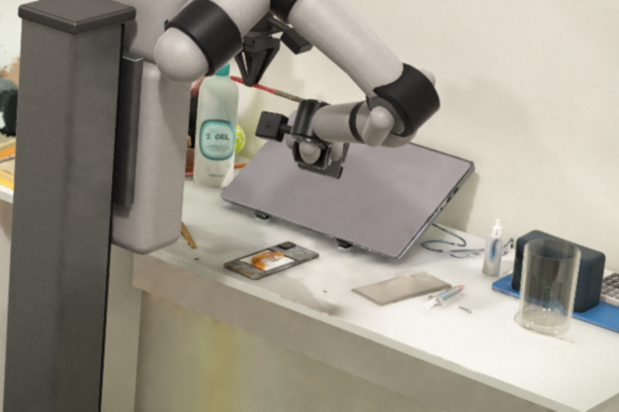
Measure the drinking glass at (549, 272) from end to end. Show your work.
Actual size ≈ 14.7 cm
Edge pixels: (542, 335), (554, 239)
Size in pixels = √((554 − 542)² + (335 − 239)²) = 97 px
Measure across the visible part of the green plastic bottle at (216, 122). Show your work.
Actual size ≈ 19.4 cm
Edge pixels: (211, 187), (220, 75)
Size in pixels = √((220 − 211)² + (187 − 75)²) = 112 px
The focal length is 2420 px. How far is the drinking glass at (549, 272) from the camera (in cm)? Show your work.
Depth = focal length × actual size / size in pixels = 2420 × 14.7 / 97 = 366.7 cm
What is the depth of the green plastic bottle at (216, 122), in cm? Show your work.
Depth = focal length × actual size / size in pixels = 2420 × 19.4 / 112 = 419.2 cm
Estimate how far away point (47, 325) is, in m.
3.404
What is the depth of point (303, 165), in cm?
374.4
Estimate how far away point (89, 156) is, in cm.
335.2
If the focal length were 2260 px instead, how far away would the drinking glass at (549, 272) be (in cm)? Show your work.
Depth = focal length × actual size / size in pixels = 2260 × 14.7 / 97 = 342.5 cm
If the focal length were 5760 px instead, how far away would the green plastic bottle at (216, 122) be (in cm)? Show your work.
Depth = focal length × actual size / size in pixels = 5760 × 19.4 / 112 = 997.7 cm
